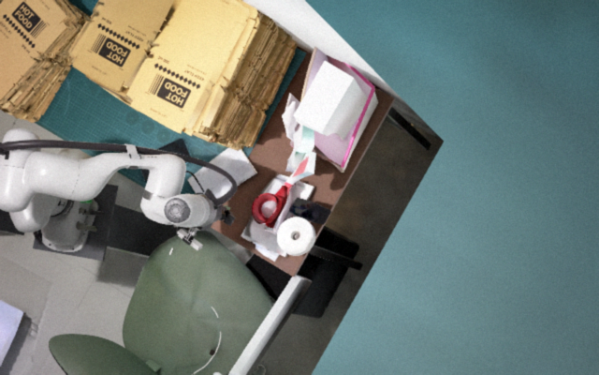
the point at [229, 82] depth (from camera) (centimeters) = 381
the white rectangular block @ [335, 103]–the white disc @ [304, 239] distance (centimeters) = 43
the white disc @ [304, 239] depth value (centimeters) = 398
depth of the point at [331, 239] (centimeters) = 446
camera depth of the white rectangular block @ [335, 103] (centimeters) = 378
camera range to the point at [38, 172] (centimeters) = 357
